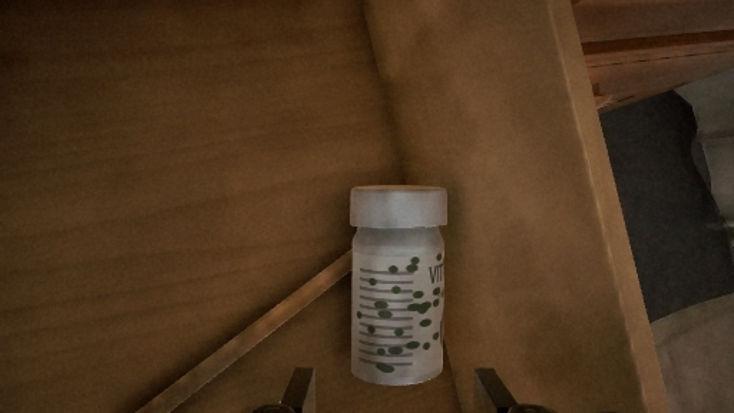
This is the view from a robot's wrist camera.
How long is the white cylindrical container located at (402, 288) in reality? Use metres. Roughly is fine.
Answer: 0.06 meters.
Does the white cylindrical container located at (402, 288) measure less than 0.07 meters from side to side?
Answer: yes
